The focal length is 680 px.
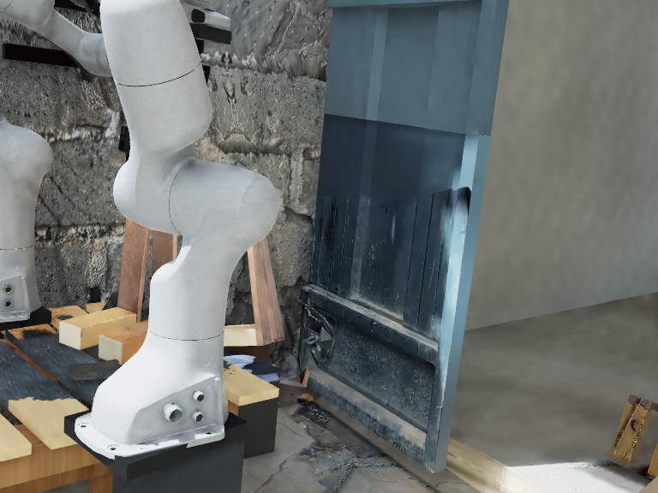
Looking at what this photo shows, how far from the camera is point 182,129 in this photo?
845 mm

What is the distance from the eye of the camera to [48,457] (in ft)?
3.429

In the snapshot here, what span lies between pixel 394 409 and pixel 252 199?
3.826 ft

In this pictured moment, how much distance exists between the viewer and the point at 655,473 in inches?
71.20

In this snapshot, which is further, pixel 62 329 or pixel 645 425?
pixel 645 425

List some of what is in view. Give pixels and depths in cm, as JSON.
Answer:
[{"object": "dark sandpaper sheet", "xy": [77, 371], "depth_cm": 125.3}]

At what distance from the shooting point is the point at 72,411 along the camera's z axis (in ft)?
3.615

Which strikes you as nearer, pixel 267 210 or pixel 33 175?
pixel 267 210

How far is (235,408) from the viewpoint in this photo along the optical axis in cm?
125.7

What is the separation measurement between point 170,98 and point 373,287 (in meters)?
1.203

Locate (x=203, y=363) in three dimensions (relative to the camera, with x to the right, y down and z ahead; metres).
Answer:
(-0.179, 0.167, 0.963)

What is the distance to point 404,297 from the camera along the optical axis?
184.0 cm

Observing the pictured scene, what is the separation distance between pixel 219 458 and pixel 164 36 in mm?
603

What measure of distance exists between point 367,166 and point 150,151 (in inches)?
43.77

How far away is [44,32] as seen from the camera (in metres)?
1.448

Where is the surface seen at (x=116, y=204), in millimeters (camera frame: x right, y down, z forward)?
(-305, -61, 972)

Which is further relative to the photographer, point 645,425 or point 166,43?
point 645,425

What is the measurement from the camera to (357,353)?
78.87 inches
